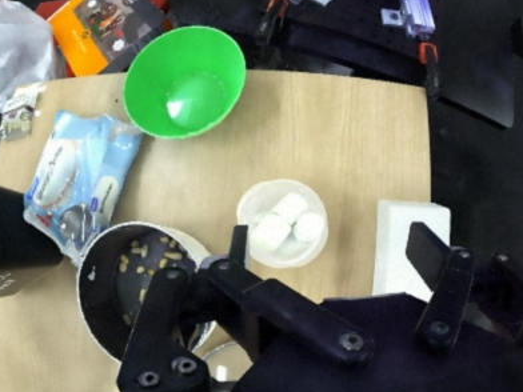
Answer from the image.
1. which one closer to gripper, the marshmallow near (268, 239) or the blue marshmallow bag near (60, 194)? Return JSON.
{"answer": "marshmallow"}
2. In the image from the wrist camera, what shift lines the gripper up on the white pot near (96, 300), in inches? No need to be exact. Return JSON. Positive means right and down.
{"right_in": -10, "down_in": 6}
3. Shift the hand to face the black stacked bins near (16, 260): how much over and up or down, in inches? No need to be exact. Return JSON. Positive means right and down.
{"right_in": -13, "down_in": 3}
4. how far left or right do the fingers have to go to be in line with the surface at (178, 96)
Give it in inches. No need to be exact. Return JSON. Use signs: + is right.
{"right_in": -6}
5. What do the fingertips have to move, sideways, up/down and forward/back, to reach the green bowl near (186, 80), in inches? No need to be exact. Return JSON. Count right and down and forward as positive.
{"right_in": -6, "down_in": -4, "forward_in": 11}
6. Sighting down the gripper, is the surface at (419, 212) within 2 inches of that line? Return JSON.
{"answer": false}
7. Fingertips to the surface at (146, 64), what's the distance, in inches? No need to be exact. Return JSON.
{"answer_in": 13}
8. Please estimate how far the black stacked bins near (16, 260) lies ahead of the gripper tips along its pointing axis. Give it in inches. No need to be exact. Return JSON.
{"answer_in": 3}
